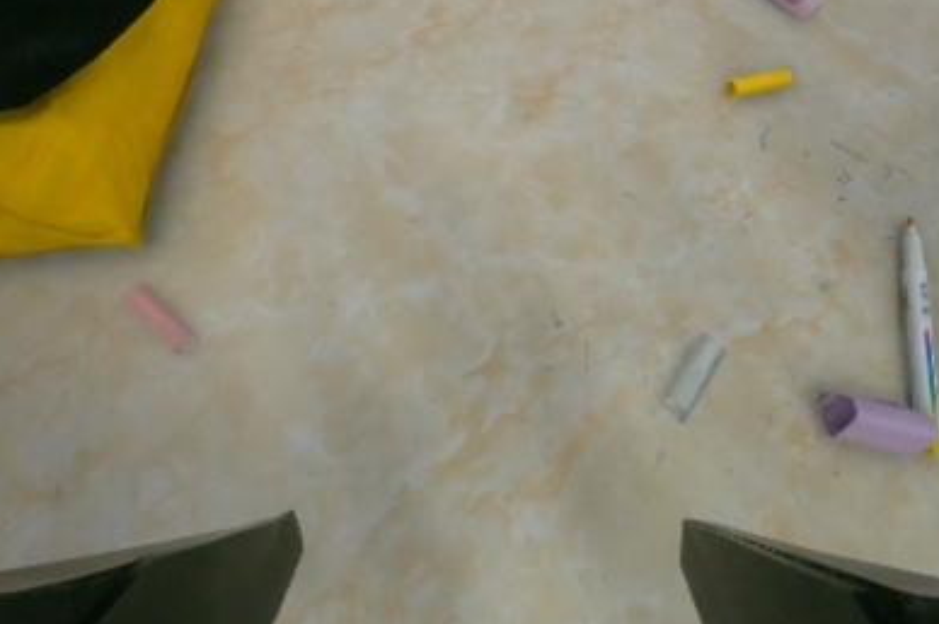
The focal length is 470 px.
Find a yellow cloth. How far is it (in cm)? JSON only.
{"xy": [32, 158], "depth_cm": 20.6}
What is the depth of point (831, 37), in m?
0.347
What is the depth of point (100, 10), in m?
0.238
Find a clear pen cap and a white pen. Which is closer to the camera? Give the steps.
Clear pen cap: pixel (695, 383), depth ~ 23.0 cm
White pen: pixel (913, 267), depth ~ 26.6 cm
Compare the depths: 23.0 < 26.6
Closer to the camera: clear pen cap
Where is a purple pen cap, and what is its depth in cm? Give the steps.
Location: (896, 426)
Edges: (873, 447), (883, 399)
Span in the image = sqrt((883 - 873)**2 + (447 - 399)**2) = 49 px
Physical span ~ 2.4 cm
Depth = focal length * physical span / span in the image = 470 * 2.4 / 49 = 23.0 cm
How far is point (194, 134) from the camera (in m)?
0.285
